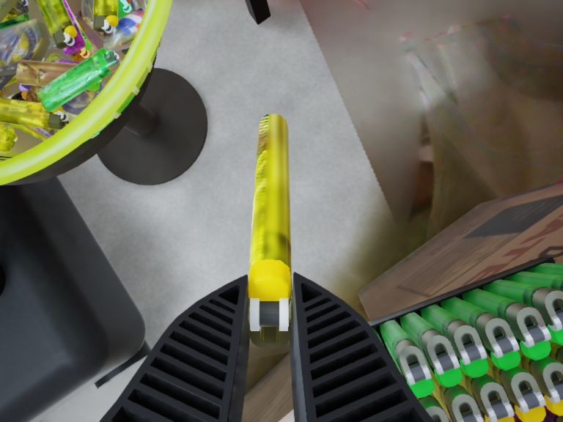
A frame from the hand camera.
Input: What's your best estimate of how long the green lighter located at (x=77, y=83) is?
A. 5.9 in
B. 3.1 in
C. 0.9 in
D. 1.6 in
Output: B
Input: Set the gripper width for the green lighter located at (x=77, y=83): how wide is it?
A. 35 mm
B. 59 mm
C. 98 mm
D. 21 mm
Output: D
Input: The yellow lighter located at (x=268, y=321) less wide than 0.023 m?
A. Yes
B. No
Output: A
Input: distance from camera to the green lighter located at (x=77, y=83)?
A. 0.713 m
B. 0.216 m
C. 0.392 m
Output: C
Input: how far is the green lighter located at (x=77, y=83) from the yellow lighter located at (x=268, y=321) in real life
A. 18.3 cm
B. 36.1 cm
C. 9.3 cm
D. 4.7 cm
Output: B
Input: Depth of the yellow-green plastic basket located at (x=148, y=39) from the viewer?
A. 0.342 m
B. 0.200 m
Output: A
